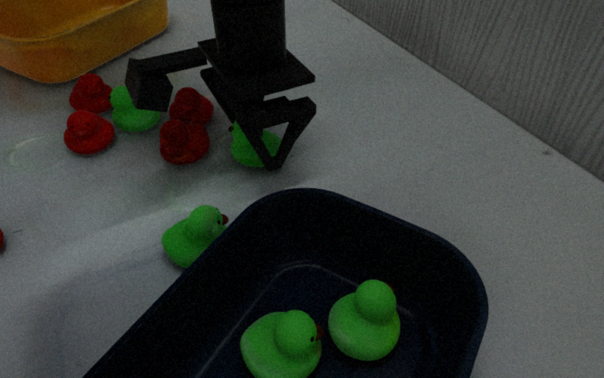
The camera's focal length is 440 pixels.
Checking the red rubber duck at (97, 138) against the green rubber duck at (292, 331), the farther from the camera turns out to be the red rubber duck.
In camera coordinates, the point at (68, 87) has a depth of 21 in.
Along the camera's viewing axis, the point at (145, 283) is 13 in out.
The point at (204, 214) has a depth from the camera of 13 in.
